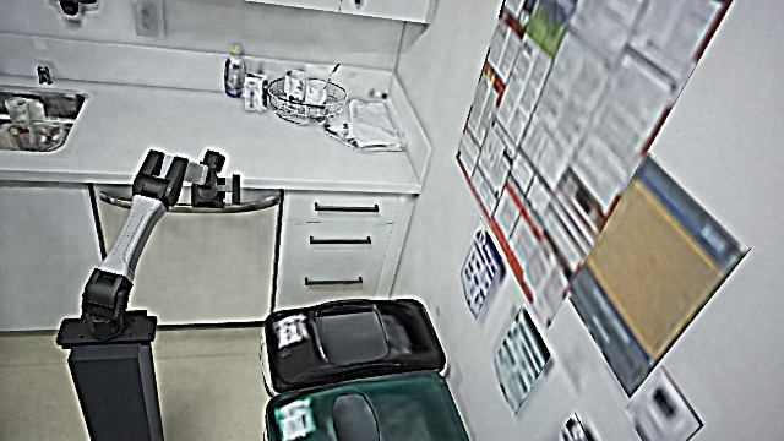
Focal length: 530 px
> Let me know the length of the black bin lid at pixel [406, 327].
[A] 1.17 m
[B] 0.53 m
B
